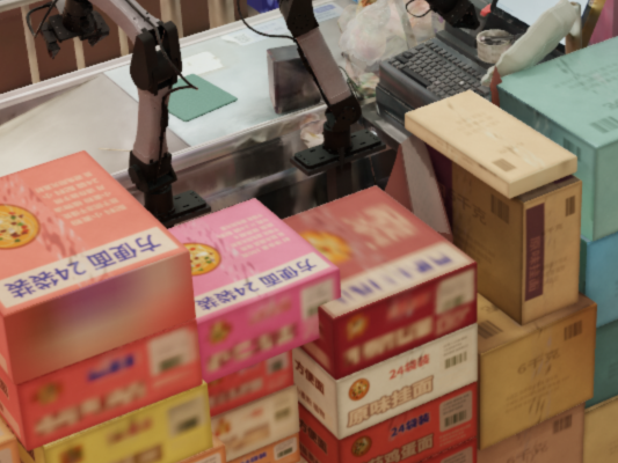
Let me know whether the point at 590,163 is farther from the camera than 2.2 meters. Yes or no?
Answer:
yes
Checking: how far is the point at 104,147 from my camera right now?
Answer:
It's 4.49 meters away.
I'd like the distance from the camera to the point at 438,98.
Answer:
Somewhere near 4.28 meters.
Next, the distance between the point at 486,369 and the point at 118,151.
Answer:
The distance is about 1.19 meters.
The point at 486,369 — depth?
Answer:
It's about 3.70 meters away.
Is the point at 118,151 set back farther from the camera than the point at 528,397? Yes or no?
Answer:
yes
What's the z-distance of the point at 372,142 from the camera?
Answer:
Looks like 4.37 meters.
How much distance lies between the point at 528,397 and the point at 590,163, point to point?
Answer:
My estimate is 0.49 meters.
